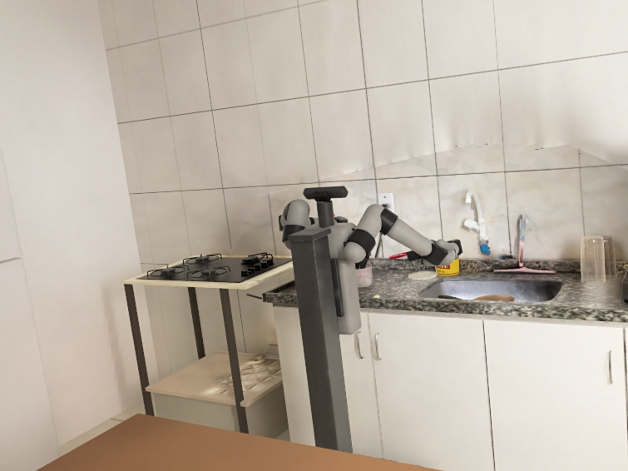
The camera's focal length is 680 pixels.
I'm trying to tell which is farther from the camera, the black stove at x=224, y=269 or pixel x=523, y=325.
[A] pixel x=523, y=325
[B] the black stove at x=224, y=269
[B] the black stove at x=224, y=269

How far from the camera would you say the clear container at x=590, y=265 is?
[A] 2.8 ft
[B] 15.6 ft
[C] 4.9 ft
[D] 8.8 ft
[D] 8.8 ft

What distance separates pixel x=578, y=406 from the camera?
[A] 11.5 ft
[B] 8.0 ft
[B] 8.0 ft

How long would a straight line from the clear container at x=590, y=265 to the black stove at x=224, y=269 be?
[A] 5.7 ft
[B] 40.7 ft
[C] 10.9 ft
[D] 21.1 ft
[A] 5.7 ft

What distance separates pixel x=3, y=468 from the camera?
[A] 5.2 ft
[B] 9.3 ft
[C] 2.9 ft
[B] 9.3 ft

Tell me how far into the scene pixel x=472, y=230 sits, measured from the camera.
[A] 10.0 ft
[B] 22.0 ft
[A] 10.0 ft

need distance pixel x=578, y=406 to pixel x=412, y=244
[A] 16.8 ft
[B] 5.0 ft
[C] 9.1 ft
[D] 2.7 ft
[D] 2.7 ft

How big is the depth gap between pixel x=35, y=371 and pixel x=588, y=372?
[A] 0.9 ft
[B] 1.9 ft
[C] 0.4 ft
[B] 1.9 ft

